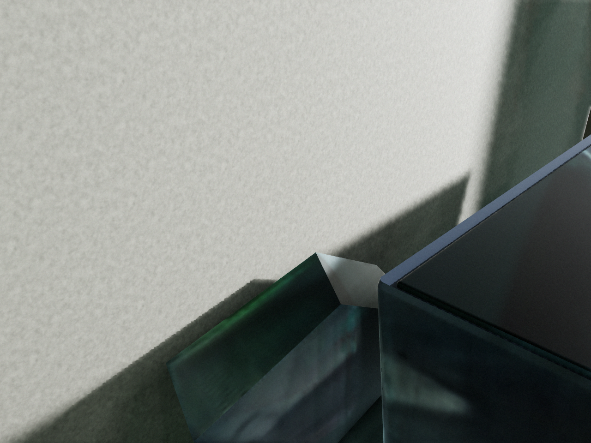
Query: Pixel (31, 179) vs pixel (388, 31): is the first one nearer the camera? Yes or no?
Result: Yes.
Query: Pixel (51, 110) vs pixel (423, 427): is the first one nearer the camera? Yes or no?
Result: Yes.
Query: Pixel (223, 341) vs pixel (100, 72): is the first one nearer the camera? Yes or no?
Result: No.
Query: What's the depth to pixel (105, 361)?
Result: Close to 36.1 centimetres.
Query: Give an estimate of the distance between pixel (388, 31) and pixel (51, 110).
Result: I get 25.8 centimetres.
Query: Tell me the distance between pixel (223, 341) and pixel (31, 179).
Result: Around 13.8 centimetres.
